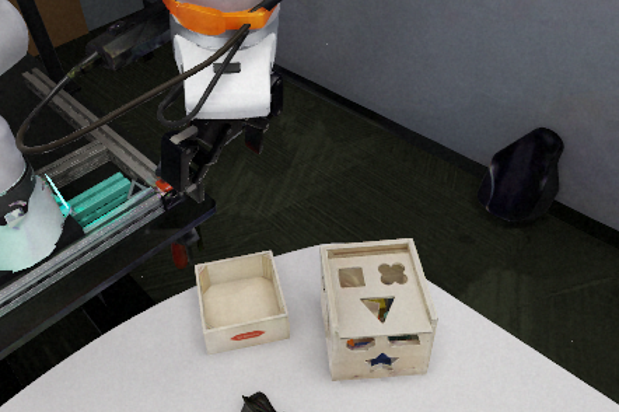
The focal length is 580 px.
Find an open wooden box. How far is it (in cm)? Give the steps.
Pixel: (238, 286)
Edges: (232, 257), (250, 345)
Size in pixels = √((250 - 232)² + (345 - 257)²) = 90 px
Physical size ≈ 14.4 cm
Distance from the camera = focal length × physical size / size in pixels = 580 × 14.4 / 90 = 92.8 cm
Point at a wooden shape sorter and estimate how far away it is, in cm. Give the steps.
Pixel: (384, 261)
Edges: (373, 241), (384, 376)
Size in pixels = √((384 - 373)² + (376 - 241)²) = 135 px
Physical size ≈ 19.4 cm
Distance from the camera = focal length × physical size / size in pixels = 580 × 19.4 / 135 = 83.3 cm
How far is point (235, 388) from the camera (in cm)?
85.6
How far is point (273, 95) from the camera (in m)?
0.591
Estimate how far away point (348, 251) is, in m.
0.869
